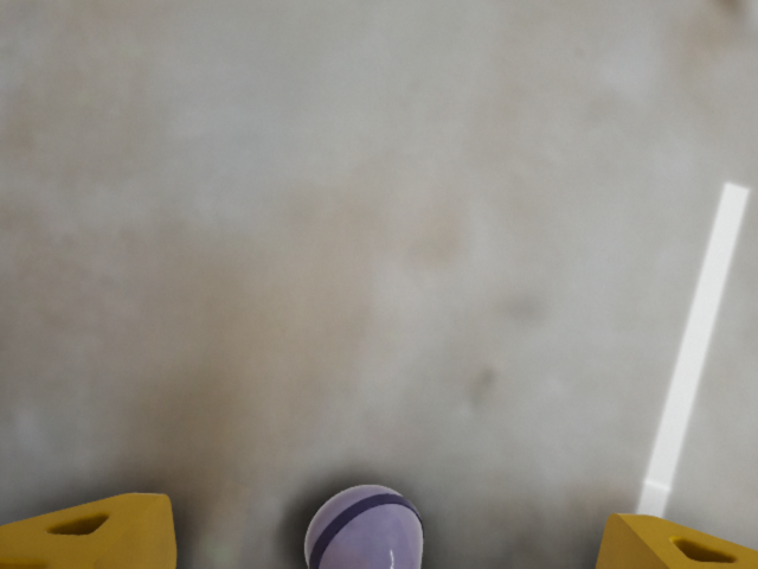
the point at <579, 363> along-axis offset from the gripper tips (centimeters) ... 2.1
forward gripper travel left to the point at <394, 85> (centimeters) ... 4.5
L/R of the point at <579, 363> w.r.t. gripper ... right
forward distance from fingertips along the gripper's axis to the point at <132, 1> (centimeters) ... 5.2
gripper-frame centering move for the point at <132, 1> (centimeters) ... 4.3 left; 6.5 up
